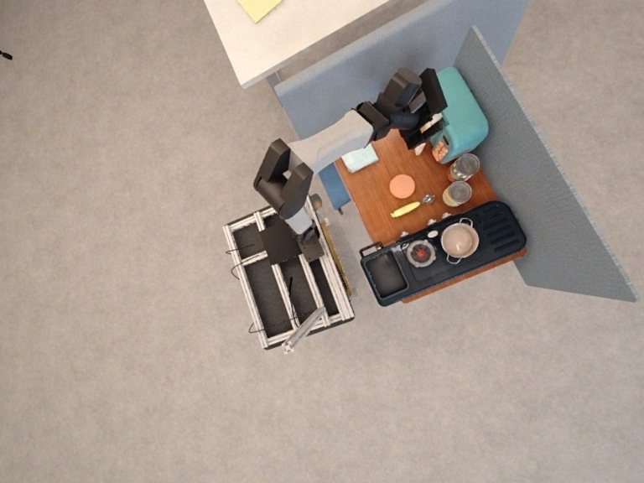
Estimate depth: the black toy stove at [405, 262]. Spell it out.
seventy-nine centimetres
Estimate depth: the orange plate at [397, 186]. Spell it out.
eighty-five centimetres
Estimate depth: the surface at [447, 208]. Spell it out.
eighty-three centimetres
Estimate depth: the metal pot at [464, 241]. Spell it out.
seventy-five centimetres
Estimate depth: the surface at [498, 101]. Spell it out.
sixty-three centimetres
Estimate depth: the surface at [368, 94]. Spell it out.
eighty-four centimetres
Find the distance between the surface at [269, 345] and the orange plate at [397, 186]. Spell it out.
seventy-two centimetres
